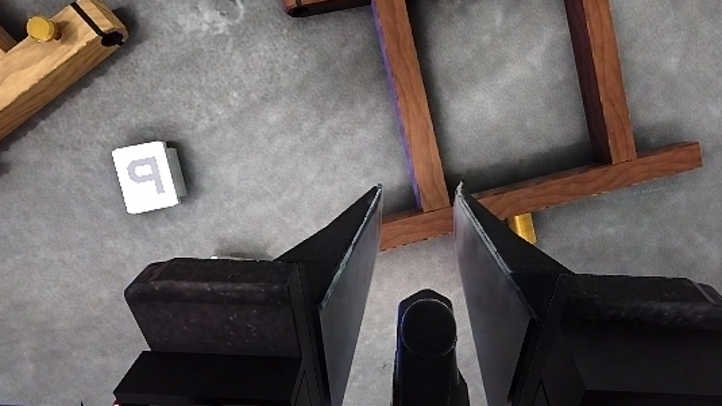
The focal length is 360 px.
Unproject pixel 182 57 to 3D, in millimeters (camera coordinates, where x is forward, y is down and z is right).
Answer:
(181, -71, -83)

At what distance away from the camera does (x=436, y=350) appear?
27 millimetres

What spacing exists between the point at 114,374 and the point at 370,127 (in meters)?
0.17

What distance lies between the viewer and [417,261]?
19.4 centimetres

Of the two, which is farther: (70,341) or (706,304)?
(70,341)

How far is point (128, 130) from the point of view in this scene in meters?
0.18

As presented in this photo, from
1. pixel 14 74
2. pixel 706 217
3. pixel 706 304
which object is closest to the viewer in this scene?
pixel 706 304

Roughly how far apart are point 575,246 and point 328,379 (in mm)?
169

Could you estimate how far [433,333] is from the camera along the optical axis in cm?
2.7

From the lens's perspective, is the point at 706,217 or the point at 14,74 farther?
the point at 706,217

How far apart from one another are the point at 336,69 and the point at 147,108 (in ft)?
0.30

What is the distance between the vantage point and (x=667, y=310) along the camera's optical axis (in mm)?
52

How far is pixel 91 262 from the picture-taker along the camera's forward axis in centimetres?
19.3

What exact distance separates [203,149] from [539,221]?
17.9 centimetres

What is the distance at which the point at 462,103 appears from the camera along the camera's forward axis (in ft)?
0.60

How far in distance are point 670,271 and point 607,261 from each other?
4.1 centimetres

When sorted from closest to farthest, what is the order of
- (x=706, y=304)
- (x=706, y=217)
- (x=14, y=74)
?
1. (x=706, y=304)
2. (x=14, y=74)
3. (x=706, y=217)

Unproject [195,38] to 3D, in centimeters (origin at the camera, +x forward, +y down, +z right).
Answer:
(18.0, -8.0, -7.8)

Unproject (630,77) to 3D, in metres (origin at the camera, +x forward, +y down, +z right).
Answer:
(0.182, -0.070, 0.152)

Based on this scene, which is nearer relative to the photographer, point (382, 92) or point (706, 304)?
point (706, 304)

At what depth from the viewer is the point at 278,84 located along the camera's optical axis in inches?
7.18

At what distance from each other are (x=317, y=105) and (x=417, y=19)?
68 mm

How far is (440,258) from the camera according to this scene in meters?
0.19
